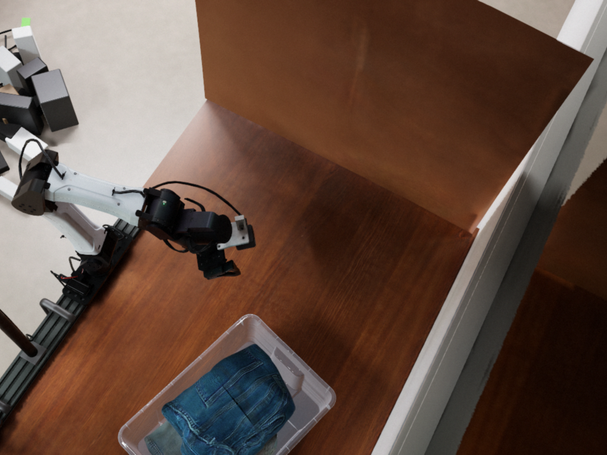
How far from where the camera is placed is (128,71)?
9.709ft

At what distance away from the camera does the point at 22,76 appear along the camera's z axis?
2.71 meters

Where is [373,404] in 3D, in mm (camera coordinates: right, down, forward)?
(161, 408, 1743)

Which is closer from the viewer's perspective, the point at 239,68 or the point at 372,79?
the point at 372,79

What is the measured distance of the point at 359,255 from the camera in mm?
1898

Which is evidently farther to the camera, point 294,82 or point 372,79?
point 294,82

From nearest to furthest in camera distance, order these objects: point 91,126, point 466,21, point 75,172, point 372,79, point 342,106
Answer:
point 466,21 → point 75,172 → point 372,79 → point 342,106 → point 91,126

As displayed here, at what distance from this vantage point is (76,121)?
9.246 ft

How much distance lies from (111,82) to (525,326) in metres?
2.28

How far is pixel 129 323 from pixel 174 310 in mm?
108

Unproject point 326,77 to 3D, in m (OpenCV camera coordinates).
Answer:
(0.051, -0.336, 1.700)

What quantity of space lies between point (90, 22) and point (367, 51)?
184.8cm

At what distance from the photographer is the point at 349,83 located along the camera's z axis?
5.501 feet

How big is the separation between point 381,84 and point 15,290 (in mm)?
1557

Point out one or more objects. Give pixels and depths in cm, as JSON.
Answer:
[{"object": "dark blue folded jeans", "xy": [235, 417], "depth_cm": 159.3}]

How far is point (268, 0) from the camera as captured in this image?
1564mm

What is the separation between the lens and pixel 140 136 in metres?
2.84

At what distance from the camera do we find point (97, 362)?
5.691ft
